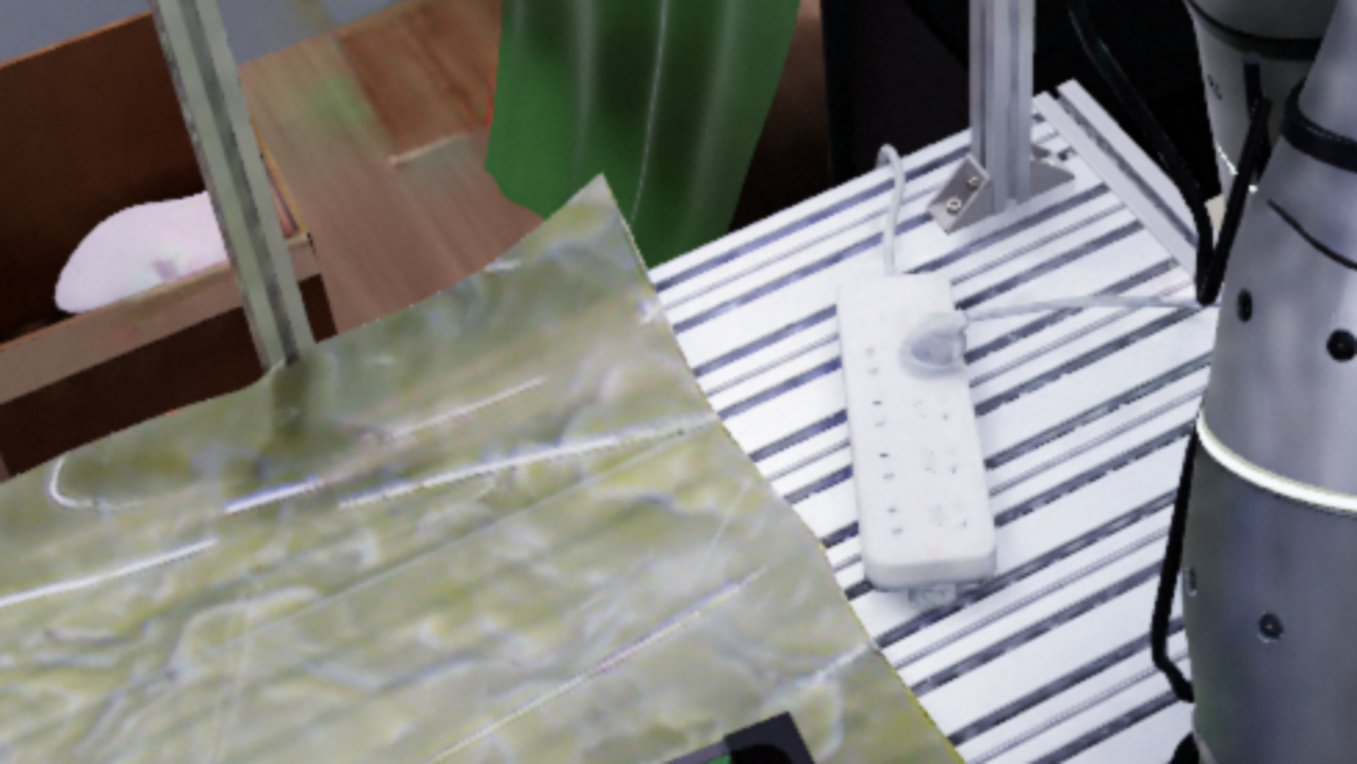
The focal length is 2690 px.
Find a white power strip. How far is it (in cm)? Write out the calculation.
Pixel: (909, 502)
Opposite edges: (850, 449), (977, 435)
Size in the image = √((977 - 850)² + (449 - 435)²) = 128 px
Actual size ≈ 7.7 cm
Distance = focal length × actual size / size in the image = 2690 × 7.7 / 128 = 161.8 cm
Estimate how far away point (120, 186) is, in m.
2.707
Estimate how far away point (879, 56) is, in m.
2.173
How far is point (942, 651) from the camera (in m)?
1.559
